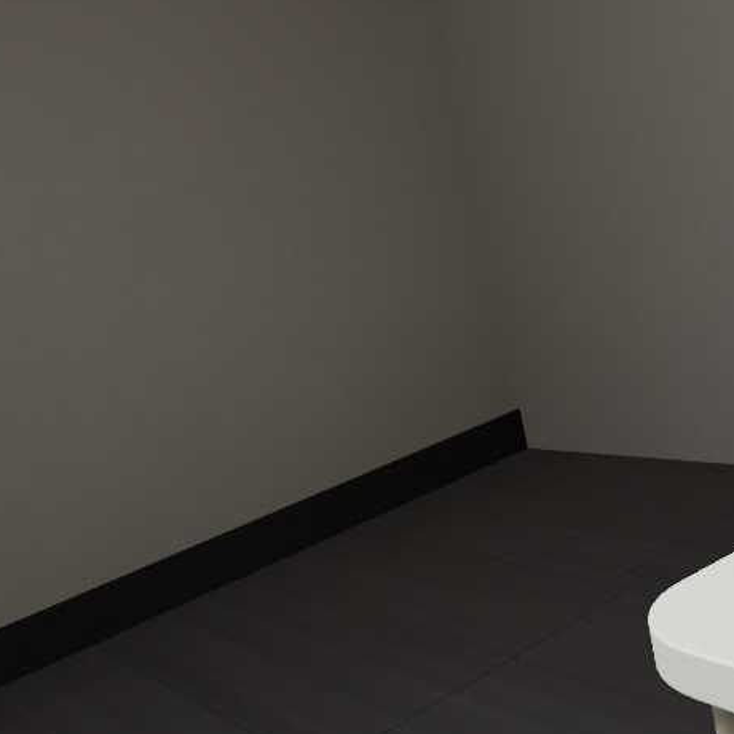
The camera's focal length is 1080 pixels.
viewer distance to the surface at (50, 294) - 6.5 ft.
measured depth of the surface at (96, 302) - 6.7 ft.
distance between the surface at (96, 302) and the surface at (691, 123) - 3.7 ft.
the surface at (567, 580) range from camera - 5.7 ft.
